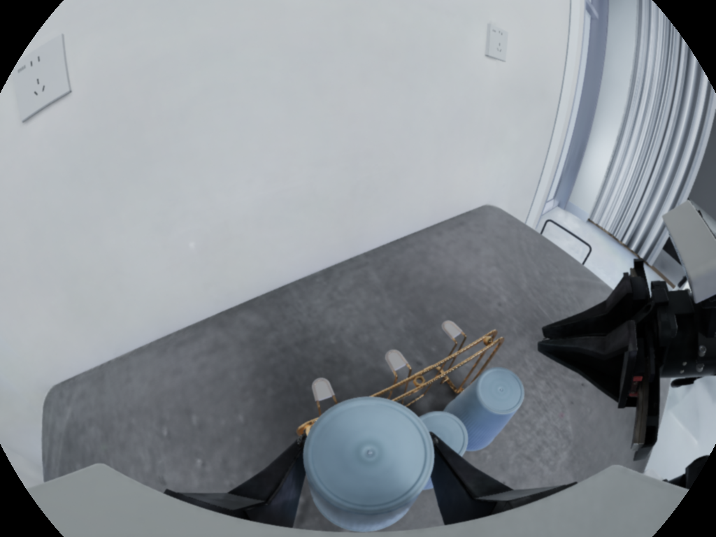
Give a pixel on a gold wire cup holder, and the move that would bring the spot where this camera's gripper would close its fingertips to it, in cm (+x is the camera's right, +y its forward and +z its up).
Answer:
(449, 326), offset (10.4, 18.4, 2.5)

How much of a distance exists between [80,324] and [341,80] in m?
0.627

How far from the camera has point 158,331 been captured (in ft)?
1.407

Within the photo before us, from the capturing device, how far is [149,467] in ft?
0.842

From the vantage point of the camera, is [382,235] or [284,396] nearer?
[284,396]

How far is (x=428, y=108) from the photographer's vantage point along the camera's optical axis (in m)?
0.484

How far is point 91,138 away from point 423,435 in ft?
1.506

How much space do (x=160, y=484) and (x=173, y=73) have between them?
1.885ft

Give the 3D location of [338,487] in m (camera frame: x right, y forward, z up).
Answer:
(-0.008, 0.087, -0.089)

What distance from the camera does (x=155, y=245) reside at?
1.145 ft

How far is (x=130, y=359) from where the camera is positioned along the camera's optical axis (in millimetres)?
394

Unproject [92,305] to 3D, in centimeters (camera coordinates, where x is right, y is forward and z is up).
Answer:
(-46.2, 31.6, -6.5)

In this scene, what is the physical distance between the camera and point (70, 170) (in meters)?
0.206

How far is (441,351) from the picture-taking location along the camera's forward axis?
0.440m

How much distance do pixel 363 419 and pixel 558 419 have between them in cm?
43.2

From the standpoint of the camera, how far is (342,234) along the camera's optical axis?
1.846 feet

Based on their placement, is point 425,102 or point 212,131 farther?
point 425,102

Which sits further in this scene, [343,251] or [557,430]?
[343,251]
